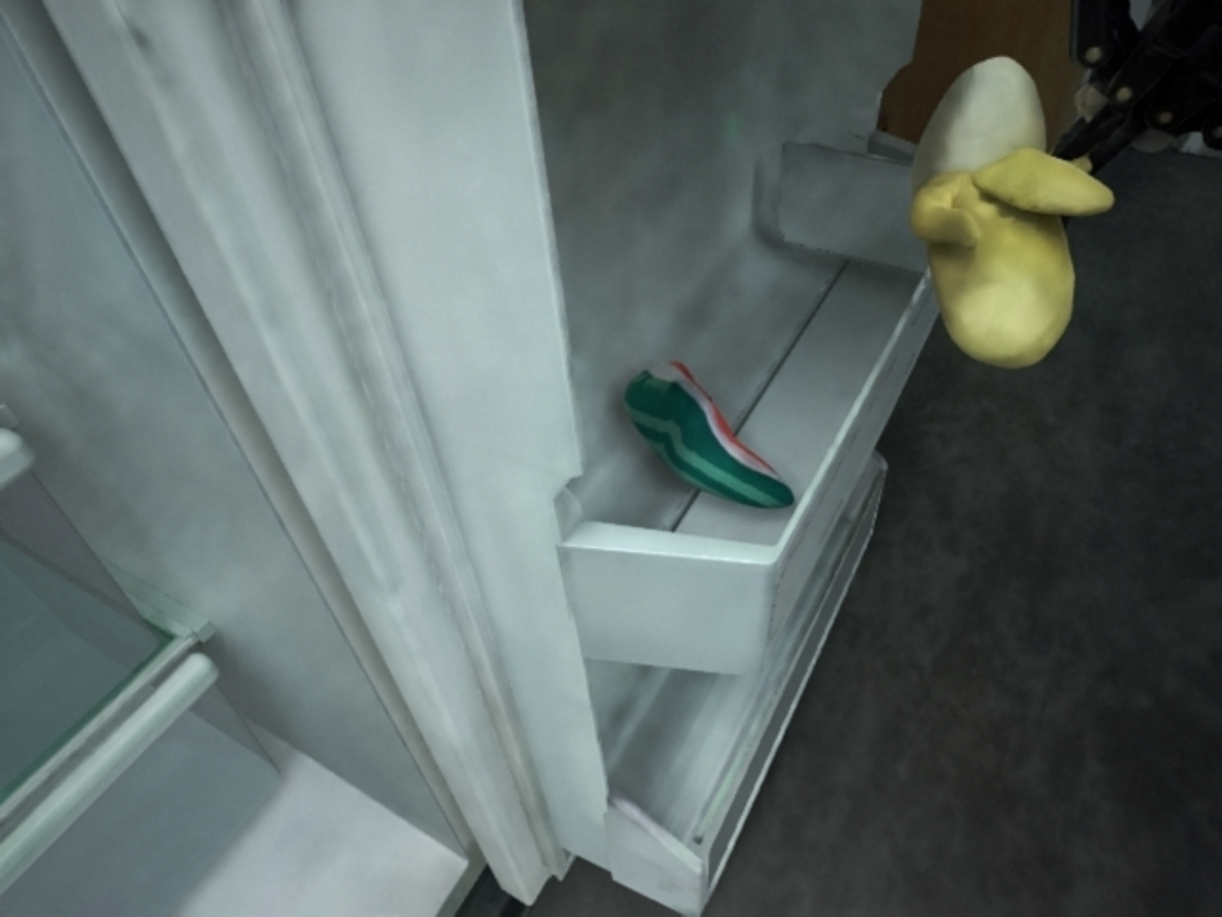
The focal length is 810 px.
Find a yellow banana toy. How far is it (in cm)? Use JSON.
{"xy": [965, 163], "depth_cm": 32.7}
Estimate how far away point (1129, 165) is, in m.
1.807
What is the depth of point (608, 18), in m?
0.382
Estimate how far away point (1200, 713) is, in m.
0.927
